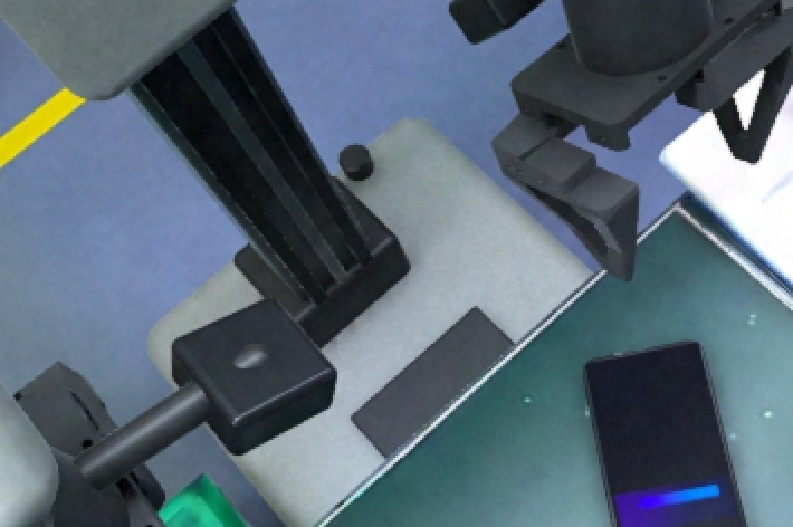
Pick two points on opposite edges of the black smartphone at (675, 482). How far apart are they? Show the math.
True span: about 6.9 cm
Edges: (605, 497), (734, 471)
Span in pixels = sqrt((734 - 605)^2 + (497 - 471)^2) = 132 px
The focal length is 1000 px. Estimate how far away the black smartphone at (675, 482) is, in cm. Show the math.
Distance = focal length * true span / span in pixels = 1000 * 6.9 / 132 = 52.3 cm
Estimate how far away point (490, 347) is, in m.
1.162
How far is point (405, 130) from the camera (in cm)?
128.7
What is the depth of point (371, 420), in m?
1.151
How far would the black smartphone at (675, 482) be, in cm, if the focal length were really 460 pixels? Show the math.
Distance = focal length * true span / span in pixels = 460 * 6.9 / 132 = 24.0 cm
